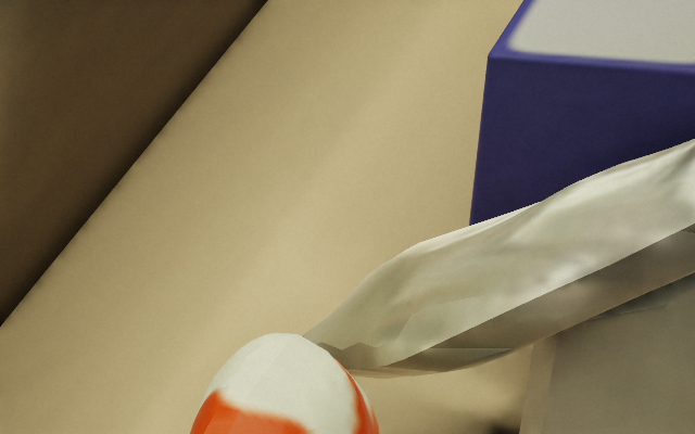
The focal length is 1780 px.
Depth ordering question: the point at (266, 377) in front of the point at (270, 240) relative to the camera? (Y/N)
Y

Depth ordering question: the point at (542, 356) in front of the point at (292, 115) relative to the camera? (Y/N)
Y

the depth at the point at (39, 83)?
0.516 m

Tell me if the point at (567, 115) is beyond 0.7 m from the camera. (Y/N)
N

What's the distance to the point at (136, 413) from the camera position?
0.518 m

